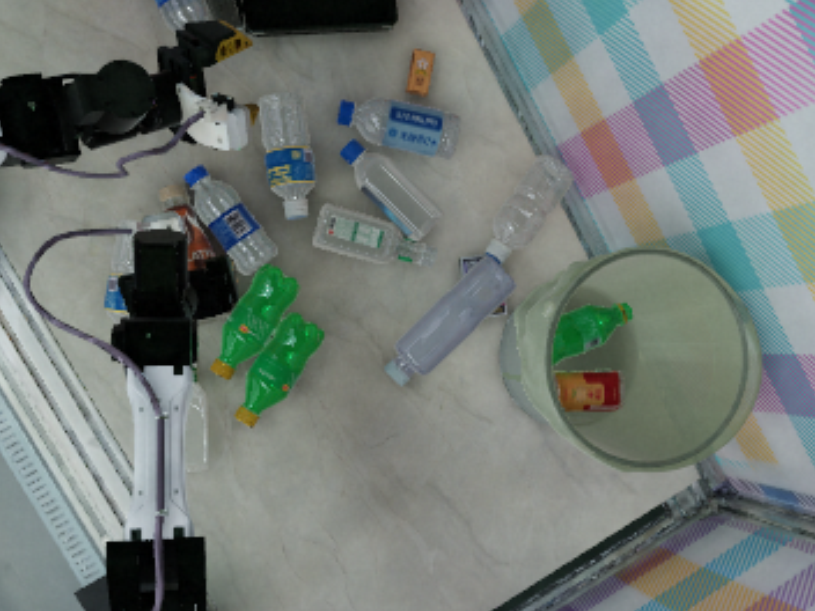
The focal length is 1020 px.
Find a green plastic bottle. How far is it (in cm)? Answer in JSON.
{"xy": [274, 385], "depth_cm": 133.9}
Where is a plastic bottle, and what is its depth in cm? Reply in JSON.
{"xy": [436, 123], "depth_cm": 137.6}
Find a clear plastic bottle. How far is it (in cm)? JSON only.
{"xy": [255, 253], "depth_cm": 133.2}
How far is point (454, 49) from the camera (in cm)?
144.4
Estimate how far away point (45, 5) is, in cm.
132.4
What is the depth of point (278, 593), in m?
1.407
